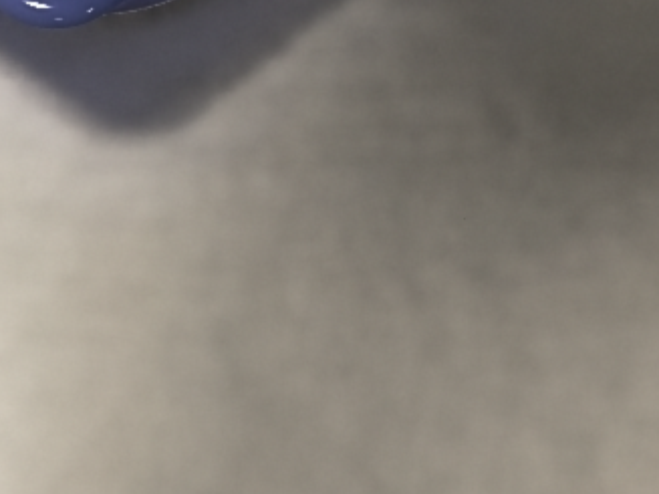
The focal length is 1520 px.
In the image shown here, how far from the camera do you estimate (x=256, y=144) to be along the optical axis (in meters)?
0.478

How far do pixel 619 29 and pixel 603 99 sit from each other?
0.035 meters

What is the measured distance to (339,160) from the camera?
0.474 metres

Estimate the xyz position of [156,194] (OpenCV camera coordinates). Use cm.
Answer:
(-5.2, -1.6, 46.6)

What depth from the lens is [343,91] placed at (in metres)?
0.492

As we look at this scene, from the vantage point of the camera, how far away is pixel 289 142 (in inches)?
18.85

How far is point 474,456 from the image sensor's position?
1.344ft

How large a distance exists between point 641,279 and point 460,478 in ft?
0.284

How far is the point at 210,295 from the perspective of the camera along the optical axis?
1.452ft

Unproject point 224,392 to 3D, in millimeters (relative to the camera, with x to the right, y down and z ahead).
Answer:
(-28, 39, 423)

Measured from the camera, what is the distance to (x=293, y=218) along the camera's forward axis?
1.509 ft

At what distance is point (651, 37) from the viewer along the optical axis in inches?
20.00

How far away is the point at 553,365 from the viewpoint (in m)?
0.427

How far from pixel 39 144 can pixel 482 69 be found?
0.144 m

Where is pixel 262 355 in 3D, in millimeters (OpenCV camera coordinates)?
(-18, 30, 430)
